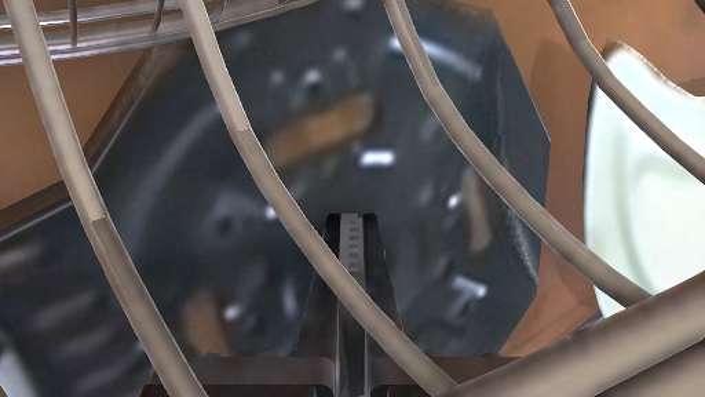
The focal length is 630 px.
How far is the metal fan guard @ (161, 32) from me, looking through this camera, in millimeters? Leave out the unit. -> 117
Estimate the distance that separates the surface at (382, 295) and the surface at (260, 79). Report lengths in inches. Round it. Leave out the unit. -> 2
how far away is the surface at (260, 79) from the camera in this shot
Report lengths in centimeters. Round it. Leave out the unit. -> 13
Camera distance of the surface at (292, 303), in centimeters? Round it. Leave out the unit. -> 16
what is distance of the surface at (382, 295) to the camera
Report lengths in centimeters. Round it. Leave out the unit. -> 12
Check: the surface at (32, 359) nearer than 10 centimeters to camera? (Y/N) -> N
